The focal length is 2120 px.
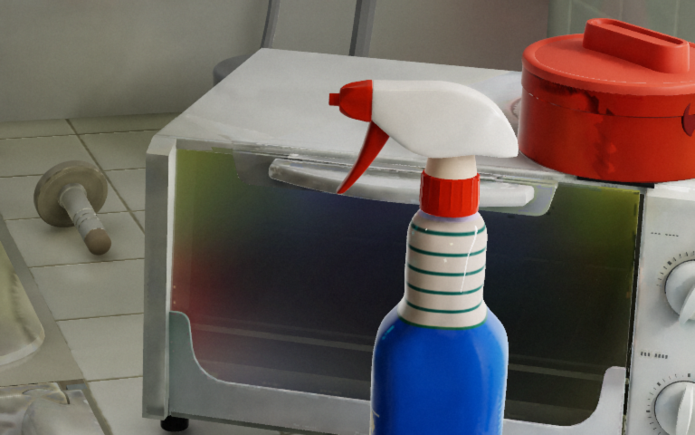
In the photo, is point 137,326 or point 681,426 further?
point 137,326

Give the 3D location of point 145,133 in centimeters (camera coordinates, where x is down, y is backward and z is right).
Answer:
(-7.6, -192.9, -18.4)

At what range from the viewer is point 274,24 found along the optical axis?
5.640ft

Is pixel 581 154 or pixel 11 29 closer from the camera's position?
pixel 581 154

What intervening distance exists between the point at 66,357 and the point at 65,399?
7.6 cm

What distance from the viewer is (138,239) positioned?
165.7cm

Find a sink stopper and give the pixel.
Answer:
(64, 207)

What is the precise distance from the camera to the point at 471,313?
1100mm

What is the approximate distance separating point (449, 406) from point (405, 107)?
0.513 ft

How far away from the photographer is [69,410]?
1345 mm

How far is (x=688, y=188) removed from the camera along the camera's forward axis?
117.8 centimetres

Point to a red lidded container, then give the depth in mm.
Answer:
[592,53], 1219 mm

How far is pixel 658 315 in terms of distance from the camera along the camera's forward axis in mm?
1201

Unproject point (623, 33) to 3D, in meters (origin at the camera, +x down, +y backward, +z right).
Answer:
(-0.105, -1.209, 0.157)

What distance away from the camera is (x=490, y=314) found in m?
1.132

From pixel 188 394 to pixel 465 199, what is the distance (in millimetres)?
270

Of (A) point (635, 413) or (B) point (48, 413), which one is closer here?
(A) point (635, 413)

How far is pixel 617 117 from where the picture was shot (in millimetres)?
1170

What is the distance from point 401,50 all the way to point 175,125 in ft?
2.671
